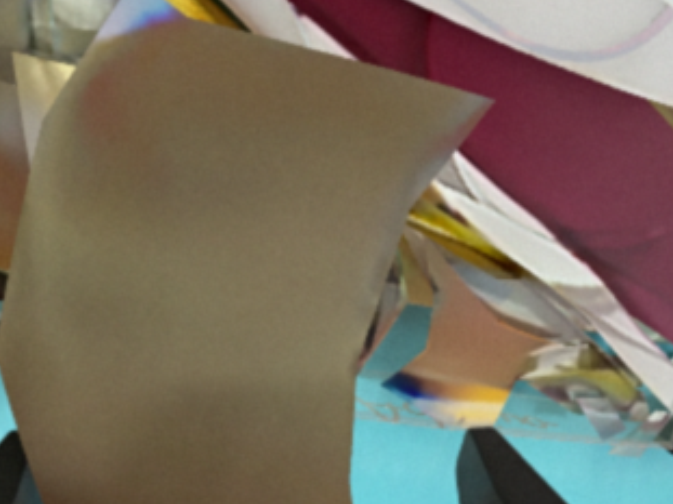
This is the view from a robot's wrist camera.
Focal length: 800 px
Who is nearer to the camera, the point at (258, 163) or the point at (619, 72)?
point at (258, 163)

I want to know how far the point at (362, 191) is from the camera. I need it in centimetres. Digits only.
10.1

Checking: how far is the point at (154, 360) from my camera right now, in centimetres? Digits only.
10.0

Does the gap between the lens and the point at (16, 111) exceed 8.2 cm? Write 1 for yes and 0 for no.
1

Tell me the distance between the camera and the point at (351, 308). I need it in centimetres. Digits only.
10.4

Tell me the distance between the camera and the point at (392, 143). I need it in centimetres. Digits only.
10.1

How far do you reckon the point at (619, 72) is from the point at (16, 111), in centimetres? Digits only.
16.2

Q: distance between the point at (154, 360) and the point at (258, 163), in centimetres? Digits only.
2.8

